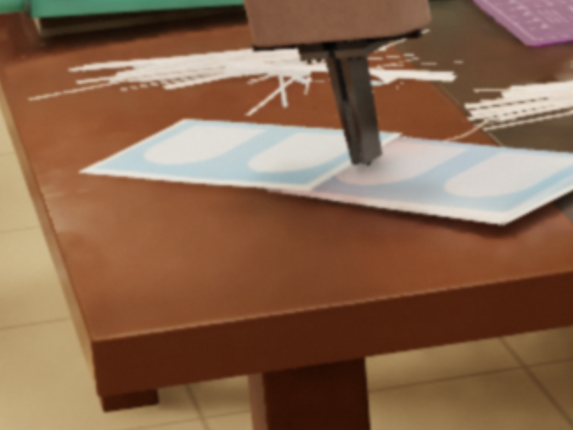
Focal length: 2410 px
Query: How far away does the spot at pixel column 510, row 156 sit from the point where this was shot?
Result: Relative to the camera, the spot at pixel column 510, row 156 sits at a depth of 6.0 feet.
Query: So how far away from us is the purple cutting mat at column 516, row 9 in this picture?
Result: The camera is separated from the purple cutting mat at column 516, row 9 by 7.4 feet.
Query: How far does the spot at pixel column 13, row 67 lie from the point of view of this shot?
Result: Along the camera's viewing axis, the spot at pixel column 13, row 67 is 7.3 feet out.
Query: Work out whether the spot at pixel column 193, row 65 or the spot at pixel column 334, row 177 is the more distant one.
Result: Checking the spot at pixel column 193, row 65 against the spot at pixel column 334, row 177, the farther from the camera turns out to be the spot at pixel column 193, row 65.
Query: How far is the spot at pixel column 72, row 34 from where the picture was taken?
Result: The camera sees the spot at pixel column 72, row 34 at a depth of 7.7 feet.
